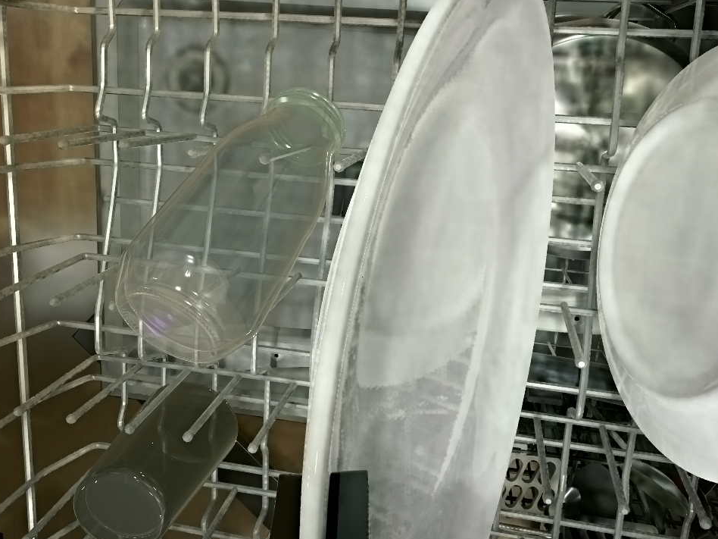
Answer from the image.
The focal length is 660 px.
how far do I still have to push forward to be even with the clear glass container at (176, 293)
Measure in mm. I'd say 159 mm.
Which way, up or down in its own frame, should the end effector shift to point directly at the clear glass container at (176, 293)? It's down.
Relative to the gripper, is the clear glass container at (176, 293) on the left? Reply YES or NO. YES
